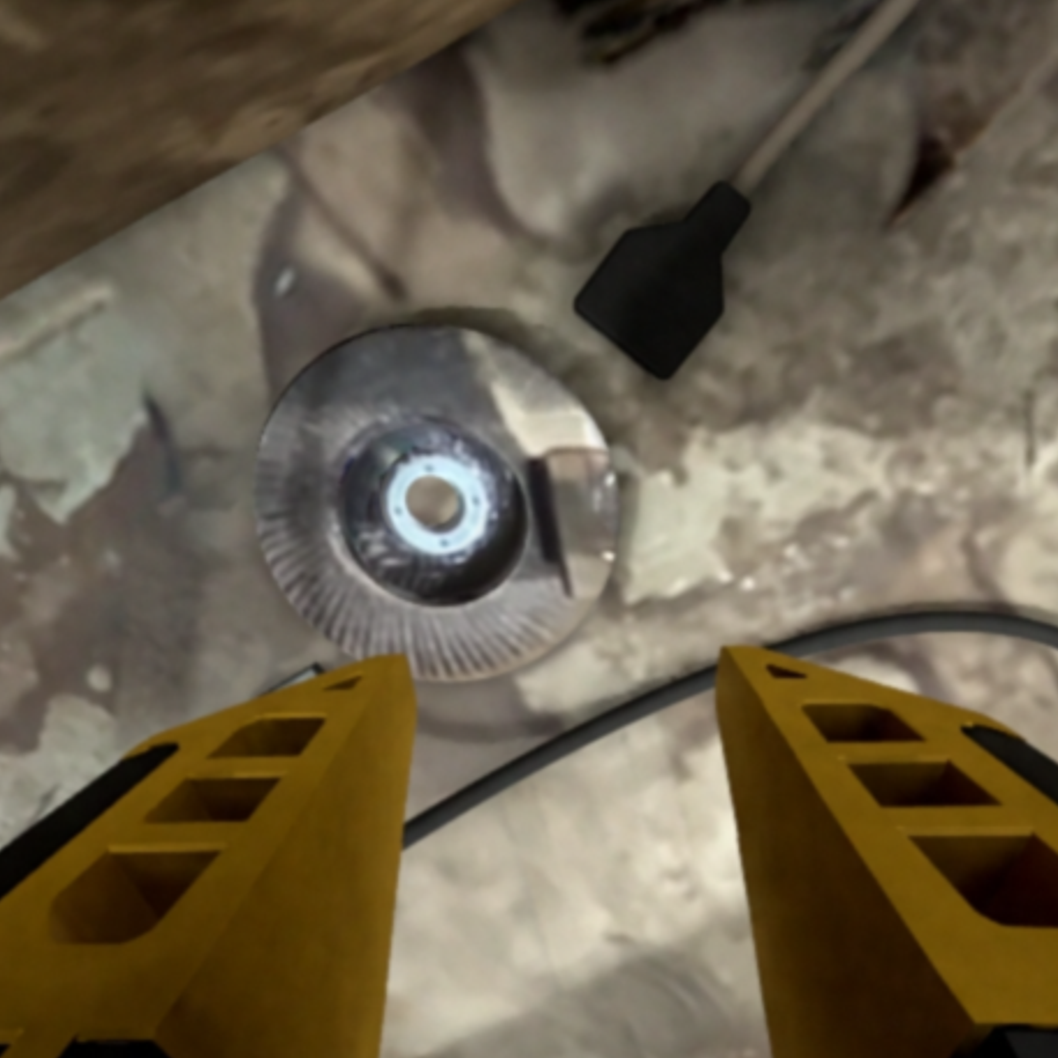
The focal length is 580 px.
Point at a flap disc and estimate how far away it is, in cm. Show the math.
Position in the image: (496, 600)
Edges: (252, 502), (620, 502)
Span in pixels = 620 - 252 = 368 px
Physical span ≈ 10.7 cm
Distance from the camera = focal length * physical span / span in pixels = 580 * 10.7 / 368 = 16.9 cm
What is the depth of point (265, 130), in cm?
15.2
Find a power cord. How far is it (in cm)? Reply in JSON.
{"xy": [913, 621], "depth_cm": 17.8}
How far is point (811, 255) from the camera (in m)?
0.16
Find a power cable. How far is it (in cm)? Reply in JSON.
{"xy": [649, 322], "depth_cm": 15.4}
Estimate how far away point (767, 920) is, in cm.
7.3
